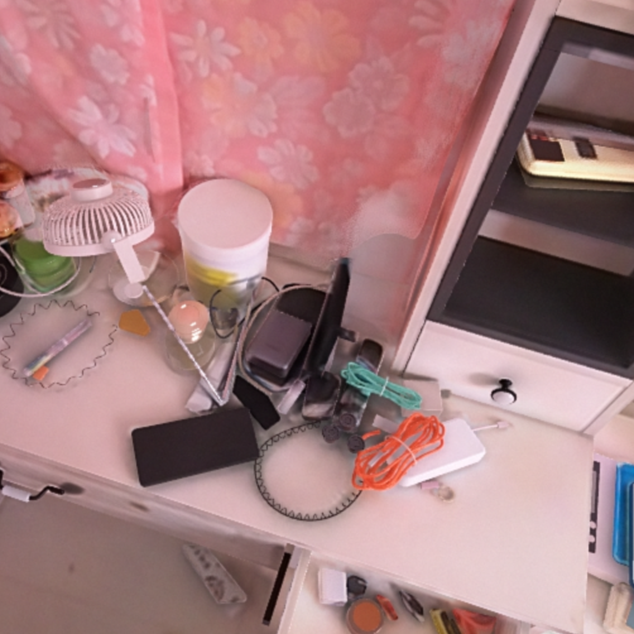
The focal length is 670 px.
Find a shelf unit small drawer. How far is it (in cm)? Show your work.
Location: (520, 371)
Edges: (413, 348), (607, 405)
Size in pixels = sqrt((607 - 413)**2 + (405 - 348)**2) = 202 px
True size ~ 23.7 cm
Distance from the camera = focal length * true size / size in pixels = 670 * 23.7 / 202 = 78.6 cm
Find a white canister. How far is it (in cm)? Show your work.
Location: (225, 209)
Edges: (216, 287), (229, 179)
Size in pixels = sqrt((229 - 216)**2 + (287 - 179)**2) = 109 px
True size ~ 13.9 cm
Distance from the camera = focal length * true size / size in pixels = 670 * 13.9 / 109 = 85.4 cm
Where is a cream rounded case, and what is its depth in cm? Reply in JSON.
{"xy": [555, 172], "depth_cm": 61.5}
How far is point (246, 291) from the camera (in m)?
0.882
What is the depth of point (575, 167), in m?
0.620
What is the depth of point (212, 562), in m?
1.414
